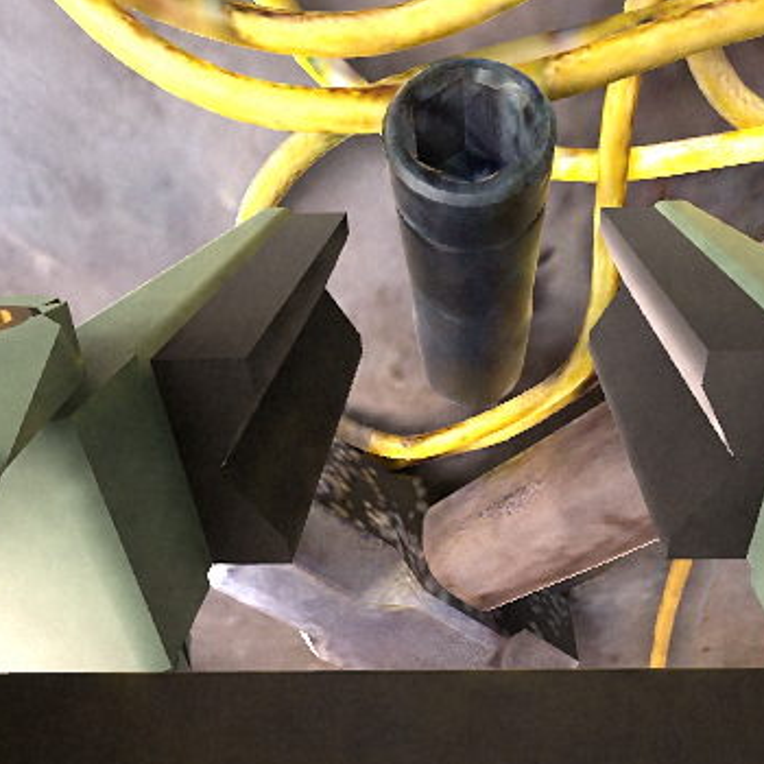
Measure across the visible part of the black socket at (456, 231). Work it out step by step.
Real size ≈ 2.1 cm
Opposite edges: (399, 231), (542, 231)
Size in the image = 542 - 399 = 143 px
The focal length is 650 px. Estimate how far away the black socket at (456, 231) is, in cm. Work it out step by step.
Depth = focal length × real size / size in the image = 650 × 2.1 / 143 = 9.5 cm
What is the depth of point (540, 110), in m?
0.08
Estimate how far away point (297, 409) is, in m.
0.07
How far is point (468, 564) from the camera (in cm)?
15.7
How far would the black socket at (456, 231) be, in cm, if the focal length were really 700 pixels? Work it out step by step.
Depth = focal length × real size / size in the image = 700 × 2.1 / 143 = 10.3 cm
